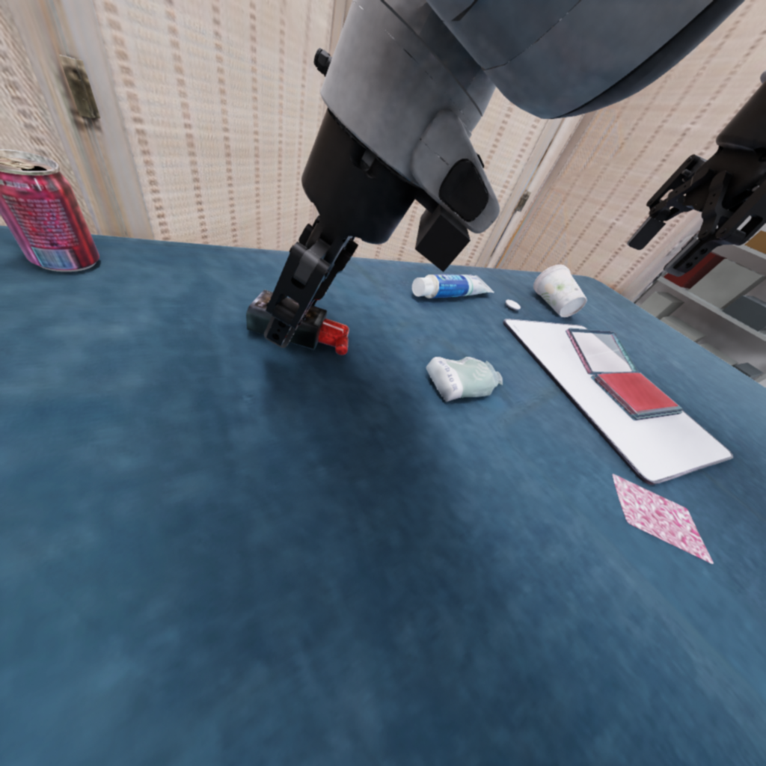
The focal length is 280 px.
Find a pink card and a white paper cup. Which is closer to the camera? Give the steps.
Pink card: pixel (645, 510), depth: about 28.4 cm
White paper cup: pixel (561, 301), depth: about 56.0 cm
Compare the depths: 28.4 < 56.0
Closer to the camera: pink card
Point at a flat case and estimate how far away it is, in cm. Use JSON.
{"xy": [640, 400], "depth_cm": 40.5}
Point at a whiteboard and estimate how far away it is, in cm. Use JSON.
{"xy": [678, 445], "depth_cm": 37.1}
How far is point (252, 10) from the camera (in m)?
0.379
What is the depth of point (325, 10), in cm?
48.3
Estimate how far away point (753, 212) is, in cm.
27.4
